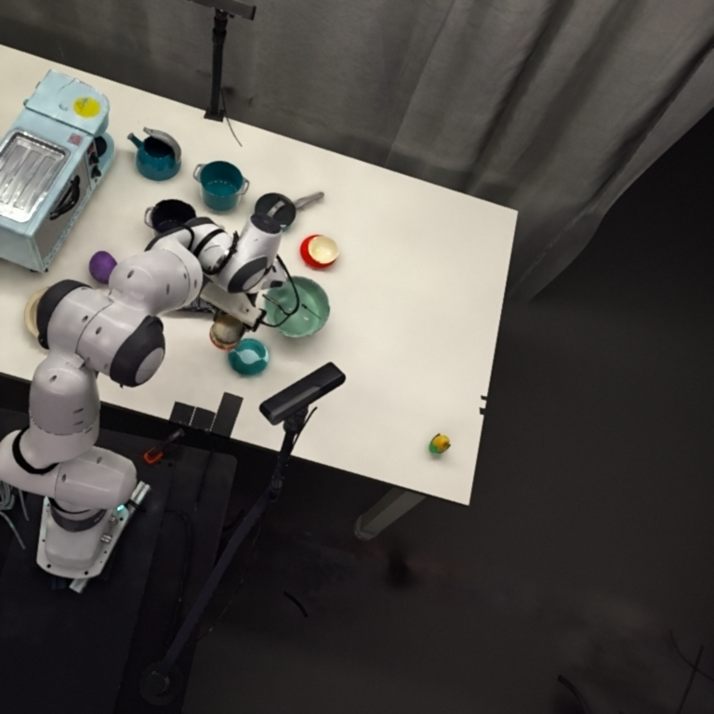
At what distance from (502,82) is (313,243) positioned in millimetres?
673

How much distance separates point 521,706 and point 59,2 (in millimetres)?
2611

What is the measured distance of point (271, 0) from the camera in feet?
6.67

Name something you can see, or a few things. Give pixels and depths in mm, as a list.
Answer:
- light blue oven (71, 125): 1856 mm
- cream yellow bowl (325, 245): 2094 mm
- teal kettle (151, 163): 2032 mm
- teal pot (222, 191): 2109 mm
- teal plate (252, 362): 1933 mm

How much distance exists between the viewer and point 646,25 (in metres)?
1.82

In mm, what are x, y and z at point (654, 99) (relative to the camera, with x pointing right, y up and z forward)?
(795, 688, 2047)

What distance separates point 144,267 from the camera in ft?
4.08

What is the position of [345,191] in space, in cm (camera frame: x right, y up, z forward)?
(-3.3, 47.4, 219.5)

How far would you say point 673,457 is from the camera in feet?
9.73

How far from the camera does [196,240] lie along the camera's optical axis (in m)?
1.54

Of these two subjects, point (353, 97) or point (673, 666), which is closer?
point (353, 97)

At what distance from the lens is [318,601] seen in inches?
98.22

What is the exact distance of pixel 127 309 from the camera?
1234 millimetres

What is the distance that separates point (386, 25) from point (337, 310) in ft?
2.48

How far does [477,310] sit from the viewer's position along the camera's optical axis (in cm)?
213.3

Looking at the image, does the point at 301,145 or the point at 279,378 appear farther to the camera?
the point at 301,145

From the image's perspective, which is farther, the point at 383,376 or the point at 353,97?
the point at 353,97

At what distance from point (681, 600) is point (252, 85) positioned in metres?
2.29
